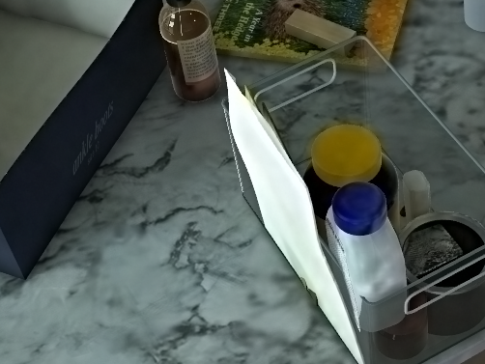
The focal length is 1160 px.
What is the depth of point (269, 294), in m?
1.015
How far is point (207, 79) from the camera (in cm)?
114.5
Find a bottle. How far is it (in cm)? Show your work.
Location: (194, 79)
Endpoints: (161, 36), (210, 25)
Size in the image = √((210 − 161)² + (36 − 25)²) = 50 px
Actual size ≈ 4.8 cm
Distance = focal length × actual size ÷ size in the image = 1160 × 4.8 ÷ 50 = 111.4 cm
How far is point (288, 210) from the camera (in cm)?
88.7
